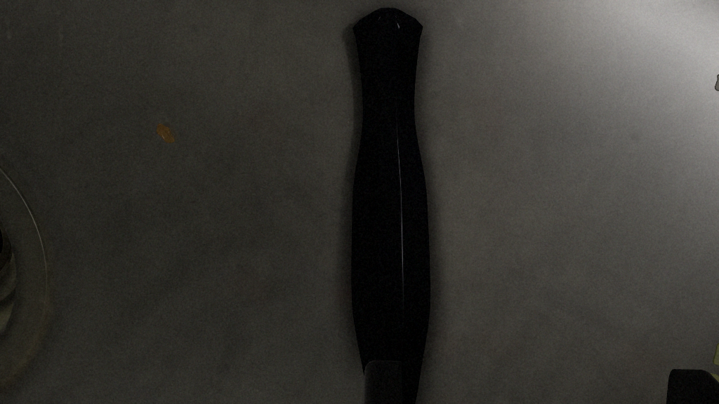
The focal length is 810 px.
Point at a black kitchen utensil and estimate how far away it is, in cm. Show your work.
Position in the image: (383, 50)
Edge pixels: (352, 205), (427, 205)
Apparent size = 427 − 352 = 75 px
Physical size ≈ 2.4 cm
Distance = focal length × physical size ÷ apparent size = 810 × 2.4 ÷ 75 = 25.9 cm
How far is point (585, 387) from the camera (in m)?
0.279
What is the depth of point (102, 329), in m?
0.287
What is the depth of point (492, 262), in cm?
27.4
